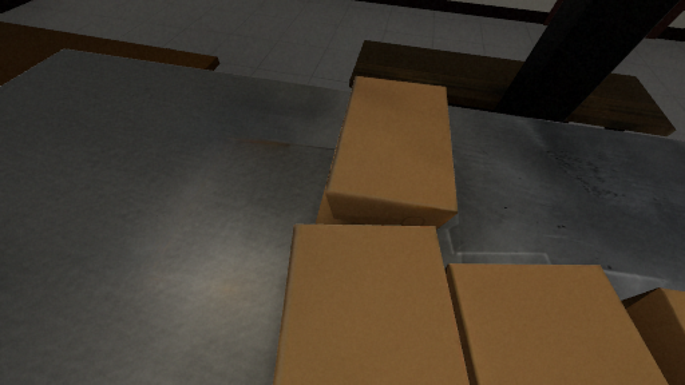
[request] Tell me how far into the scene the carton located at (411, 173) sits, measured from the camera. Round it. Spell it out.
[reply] seven inches
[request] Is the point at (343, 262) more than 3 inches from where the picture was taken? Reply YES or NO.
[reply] YES
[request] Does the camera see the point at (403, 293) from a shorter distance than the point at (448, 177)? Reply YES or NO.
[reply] YES
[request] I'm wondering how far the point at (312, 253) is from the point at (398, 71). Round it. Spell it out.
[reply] thirty-nine inches
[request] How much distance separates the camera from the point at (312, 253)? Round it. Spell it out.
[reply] six inches
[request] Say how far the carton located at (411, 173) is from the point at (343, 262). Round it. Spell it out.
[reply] three inches
